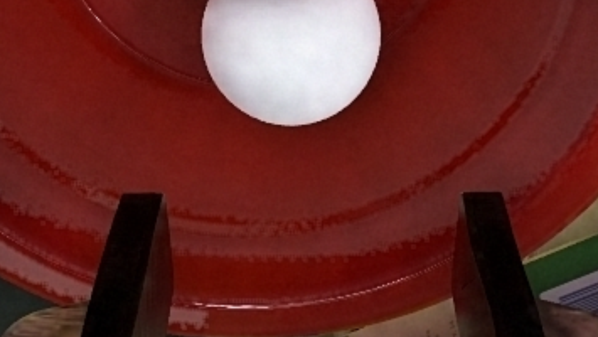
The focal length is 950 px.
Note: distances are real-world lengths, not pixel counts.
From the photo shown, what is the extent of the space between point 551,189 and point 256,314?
0.072 metres

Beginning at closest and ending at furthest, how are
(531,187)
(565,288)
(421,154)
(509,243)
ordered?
(509,243) < (531,187) < (421,154) < (565,288)

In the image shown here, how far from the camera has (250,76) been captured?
19.8 centimetres

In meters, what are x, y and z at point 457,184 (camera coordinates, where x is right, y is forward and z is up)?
(0.036, 0.216, -0.004)

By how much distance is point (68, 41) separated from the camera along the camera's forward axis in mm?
227

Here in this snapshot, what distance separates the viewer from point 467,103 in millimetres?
218

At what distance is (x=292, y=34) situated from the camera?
193mm

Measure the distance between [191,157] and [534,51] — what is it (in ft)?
0.284

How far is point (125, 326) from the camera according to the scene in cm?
13.1

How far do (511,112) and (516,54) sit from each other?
13 mm

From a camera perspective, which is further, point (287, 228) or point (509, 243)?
point (287, 228)

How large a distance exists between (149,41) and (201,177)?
3.7 centimetres

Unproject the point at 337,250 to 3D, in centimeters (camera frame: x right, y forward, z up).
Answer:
(0.9, 22.4, -1.9)

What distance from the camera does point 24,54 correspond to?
21.8 cm

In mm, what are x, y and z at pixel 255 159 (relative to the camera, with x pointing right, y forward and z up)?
(-11, 237, 2)

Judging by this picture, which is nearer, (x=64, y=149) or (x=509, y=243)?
(x=509, y=243)

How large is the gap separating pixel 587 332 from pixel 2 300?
205 mm

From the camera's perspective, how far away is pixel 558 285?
0.256 m

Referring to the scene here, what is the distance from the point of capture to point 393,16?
0.765ft

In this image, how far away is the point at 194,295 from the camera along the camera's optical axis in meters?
0.220

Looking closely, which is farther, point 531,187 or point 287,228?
point 287,228

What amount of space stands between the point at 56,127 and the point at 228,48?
5.0cm

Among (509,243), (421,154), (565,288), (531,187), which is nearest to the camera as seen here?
(509,243)
